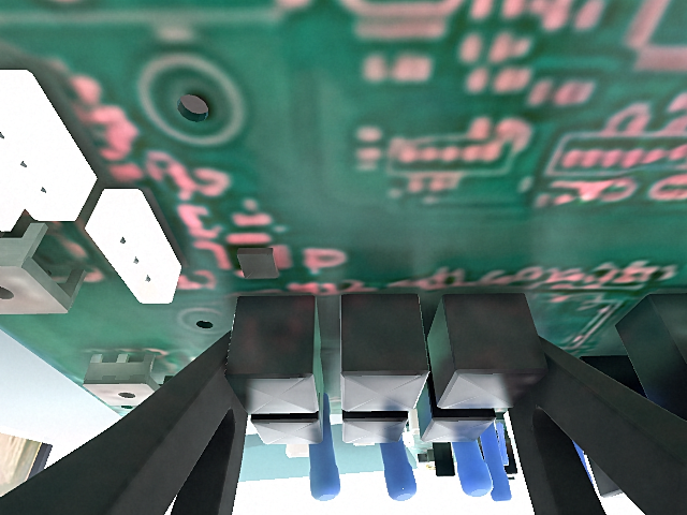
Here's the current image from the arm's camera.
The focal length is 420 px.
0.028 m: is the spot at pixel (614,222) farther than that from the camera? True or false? True
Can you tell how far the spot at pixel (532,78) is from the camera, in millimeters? 44 mm
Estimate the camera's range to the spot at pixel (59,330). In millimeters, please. 86 mm
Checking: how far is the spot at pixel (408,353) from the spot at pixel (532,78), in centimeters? 4.4 cm
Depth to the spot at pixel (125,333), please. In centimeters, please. 8.7 cm
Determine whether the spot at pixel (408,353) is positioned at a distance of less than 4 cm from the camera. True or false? False
